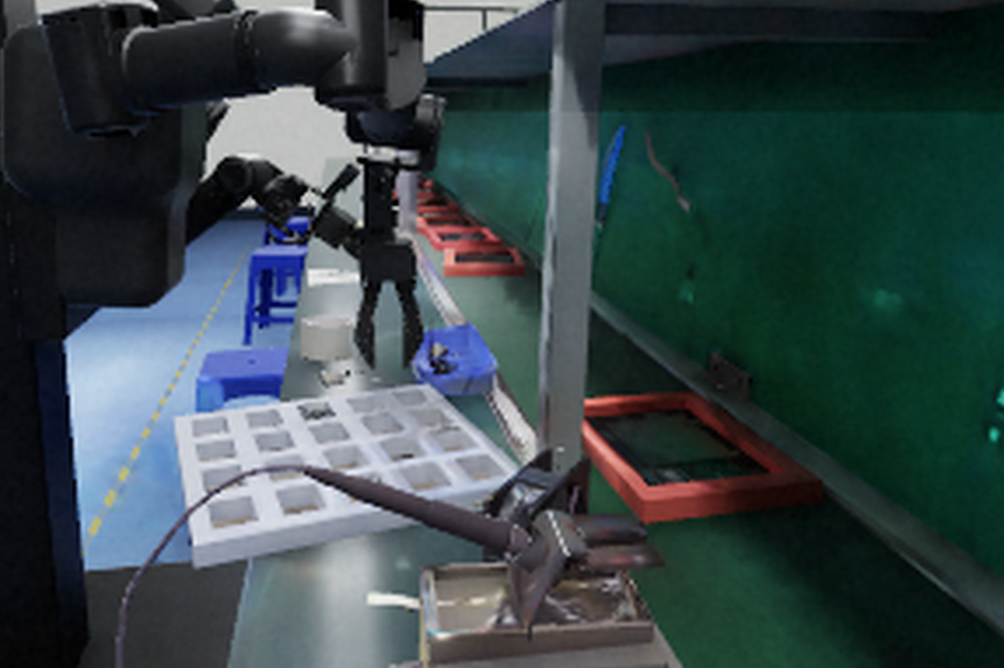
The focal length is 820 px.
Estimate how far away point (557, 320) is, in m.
0.866
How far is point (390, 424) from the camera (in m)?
1.085
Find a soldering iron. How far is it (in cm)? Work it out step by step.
Location: (369, 491)
Edges: (305, 470), (527, 544)
Apparent span = √((527 − 305)² + (544 − 470)²) = 234 px
True span ≈ 15.1 cm
Depth = focal length × true span ÷ apparent span = 820 × 15.1 ÷ 234 = 52.9 cm
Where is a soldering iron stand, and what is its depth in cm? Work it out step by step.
Location: (603, 610)
Edges: (420, 595), (628, 574)
Apparent span = √((628 − 420)² + (595 − 574)²) = 209 px
True span ≈ 14.9 cm
Depth = focal length × true span ÷ apparent span = 820 × 14.9 ÷ 209 = 58.5 cm
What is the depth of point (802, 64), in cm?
115.6
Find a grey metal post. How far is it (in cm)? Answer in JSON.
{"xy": [568, 330], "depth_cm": 87.0}
